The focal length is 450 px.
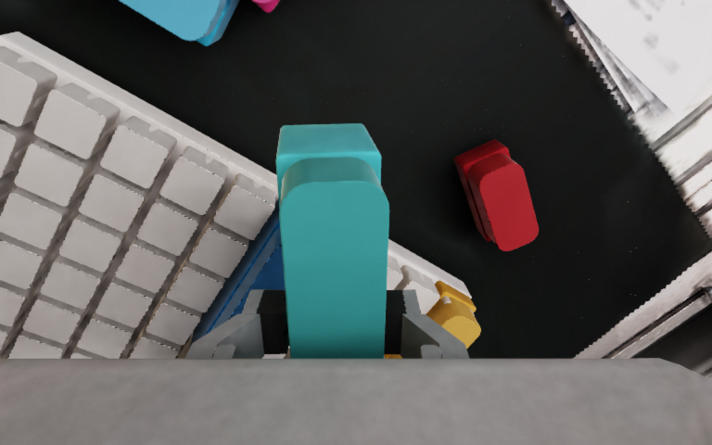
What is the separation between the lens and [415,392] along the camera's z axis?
4.22 inches

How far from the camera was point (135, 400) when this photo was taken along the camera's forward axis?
10.5 centimetres

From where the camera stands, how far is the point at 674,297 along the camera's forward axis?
0.389 metres

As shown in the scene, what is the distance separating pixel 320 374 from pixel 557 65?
10.19 inches

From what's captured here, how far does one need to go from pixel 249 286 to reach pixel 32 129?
141 mm

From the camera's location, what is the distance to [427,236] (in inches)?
12.96

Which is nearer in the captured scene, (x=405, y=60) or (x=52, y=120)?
(x=52, y=120)

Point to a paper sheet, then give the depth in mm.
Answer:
(624, 83), 291 mm

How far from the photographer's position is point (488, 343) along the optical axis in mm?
386

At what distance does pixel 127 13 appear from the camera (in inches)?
9.49

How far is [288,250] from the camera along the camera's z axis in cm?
12.0

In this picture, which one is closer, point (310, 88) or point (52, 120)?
point (52, 120)

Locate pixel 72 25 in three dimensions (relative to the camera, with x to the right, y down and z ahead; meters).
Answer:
(-0.153, -0.106, 0.240)

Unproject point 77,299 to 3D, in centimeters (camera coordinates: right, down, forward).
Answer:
(-16.9, 4.7, 27.0)

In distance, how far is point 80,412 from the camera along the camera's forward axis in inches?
4.02

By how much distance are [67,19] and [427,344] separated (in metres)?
0.251

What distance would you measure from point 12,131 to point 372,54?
19.4cm

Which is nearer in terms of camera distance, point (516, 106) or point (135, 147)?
point (135, 147)
